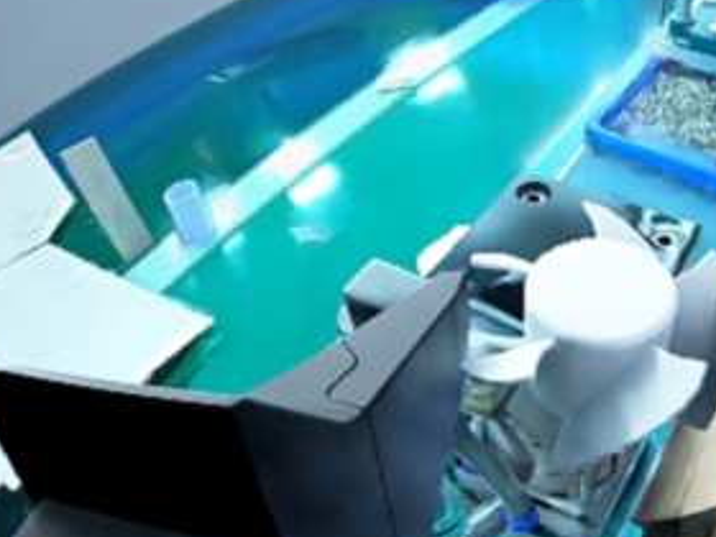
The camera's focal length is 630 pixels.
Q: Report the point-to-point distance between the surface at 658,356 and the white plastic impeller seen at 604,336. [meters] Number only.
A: 0.008
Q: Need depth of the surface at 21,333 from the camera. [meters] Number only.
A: 0.697
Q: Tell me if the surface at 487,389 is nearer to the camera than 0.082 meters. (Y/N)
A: N
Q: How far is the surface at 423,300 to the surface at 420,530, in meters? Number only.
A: 0.034
